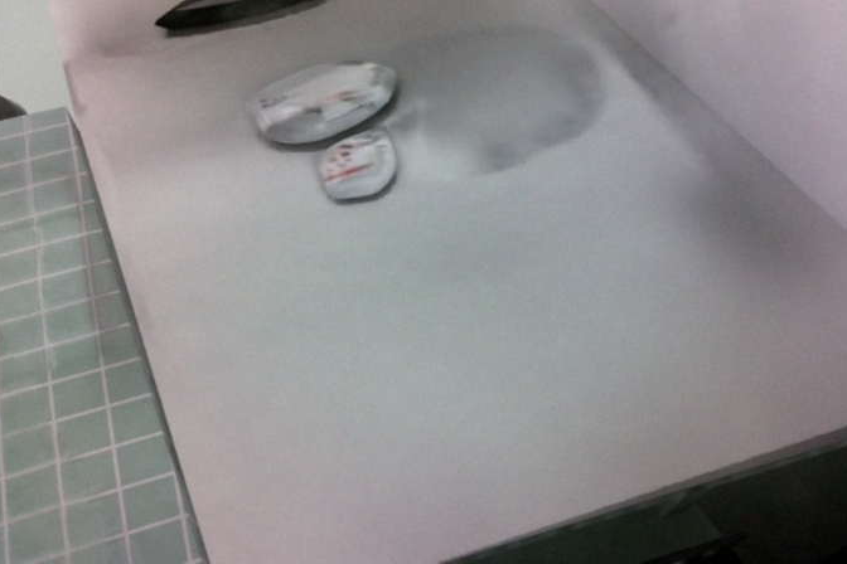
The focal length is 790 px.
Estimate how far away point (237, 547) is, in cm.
65.1
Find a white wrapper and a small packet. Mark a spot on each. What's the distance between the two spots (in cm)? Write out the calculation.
White wrapper: at (362, 84), depth ≈ 89.1 cm
Small packet: at (367, 166), depth ≈ 84.3 cm
Gap across the image ≈ 9.9 cm
Depth gap = 89.1 − 84.3 = 4.8 cm
Total distance = √(gap across the image² + depth gap²) = √(9.9² + 4.8²) = 11.0 cm
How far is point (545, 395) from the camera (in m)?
0.717
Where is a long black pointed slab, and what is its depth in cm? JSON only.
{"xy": [221, 4], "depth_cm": 95.9}
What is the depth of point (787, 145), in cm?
82.9
